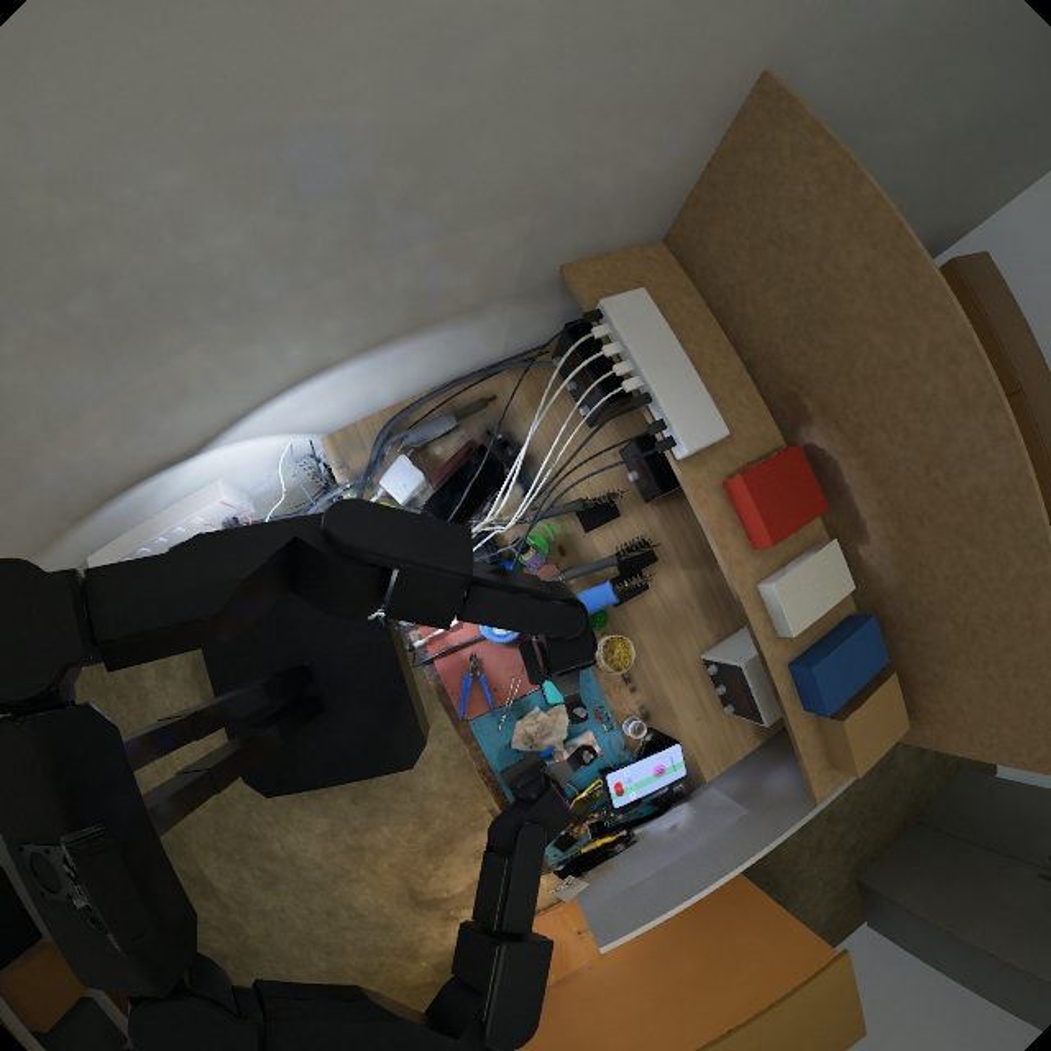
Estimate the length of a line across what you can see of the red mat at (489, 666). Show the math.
Physical span ~ 11.7 cm
Endpoints: (482, 640), (500, 706)
Span in the image = sqrt((500 - 482)**2 + (706 - 640)**2) = 68 px
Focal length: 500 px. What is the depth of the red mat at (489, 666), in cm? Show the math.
Depth = focal length * physical span / span in the image = 500 * 11.7 / 68 = 86.0 cm
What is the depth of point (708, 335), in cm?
67.3
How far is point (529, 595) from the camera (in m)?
0.56
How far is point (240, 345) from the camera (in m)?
0.48
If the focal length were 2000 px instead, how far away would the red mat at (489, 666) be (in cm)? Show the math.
Depth = focal length * physical span / span in the image = 2000 * 11.7 / 68 = 344.1 cm
